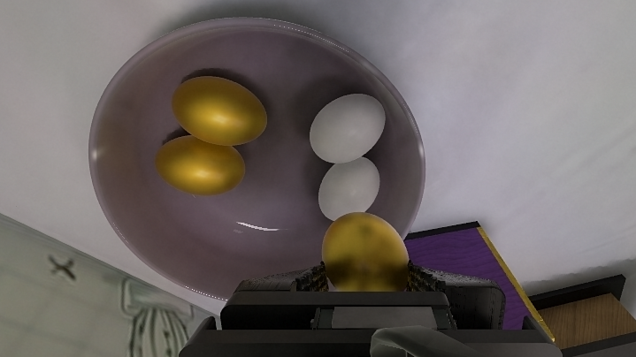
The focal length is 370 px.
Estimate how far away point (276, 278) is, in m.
0.133
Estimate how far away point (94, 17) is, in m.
0.237
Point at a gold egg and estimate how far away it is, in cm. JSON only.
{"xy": [235, 107], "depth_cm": 23.6}
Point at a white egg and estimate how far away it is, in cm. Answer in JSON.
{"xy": [353, 130], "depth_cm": 24.9}
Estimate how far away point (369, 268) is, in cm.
17.5
